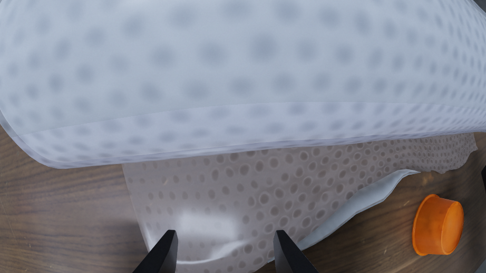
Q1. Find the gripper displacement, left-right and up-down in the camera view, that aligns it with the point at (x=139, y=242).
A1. Left: 0.061 m, then down: 0.031 m.

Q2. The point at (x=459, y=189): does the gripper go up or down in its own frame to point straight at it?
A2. Down.

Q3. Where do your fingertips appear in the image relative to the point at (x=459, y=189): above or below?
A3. Below.

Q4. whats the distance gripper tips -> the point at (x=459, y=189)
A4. 0.276 m.

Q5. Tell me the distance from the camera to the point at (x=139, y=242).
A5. 0.132 m.

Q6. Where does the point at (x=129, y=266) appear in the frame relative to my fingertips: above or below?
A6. Below.

